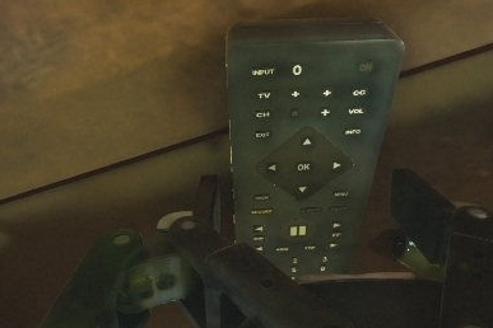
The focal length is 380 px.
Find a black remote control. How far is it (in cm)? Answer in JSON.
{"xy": [322, 117], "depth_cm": 12.8}
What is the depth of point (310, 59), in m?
0.115
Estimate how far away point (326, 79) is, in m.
0.119
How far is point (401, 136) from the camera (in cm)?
16.9
